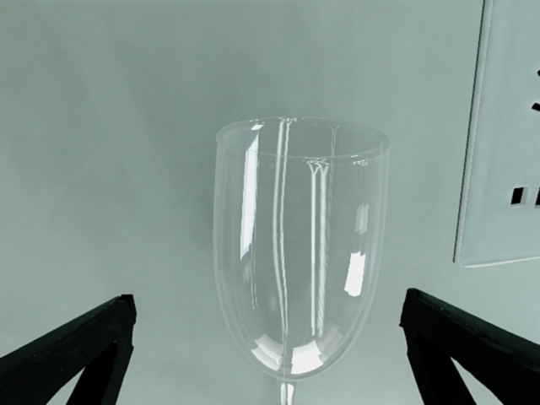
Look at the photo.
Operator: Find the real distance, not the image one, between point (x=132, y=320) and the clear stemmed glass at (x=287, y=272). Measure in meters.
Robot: 0.057m.
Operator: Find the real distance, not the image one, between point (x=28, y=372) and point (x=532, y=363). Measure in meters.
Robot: 0.092m.
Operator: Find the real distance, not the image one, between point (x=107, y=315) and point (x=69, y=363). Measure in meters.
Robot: 0.016m.
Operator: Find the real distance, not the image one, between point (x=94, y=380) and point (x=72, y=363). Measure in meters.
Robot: 0.019m.
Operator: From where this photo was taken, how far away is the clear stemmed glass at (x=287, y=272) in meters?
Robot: 0.072m.
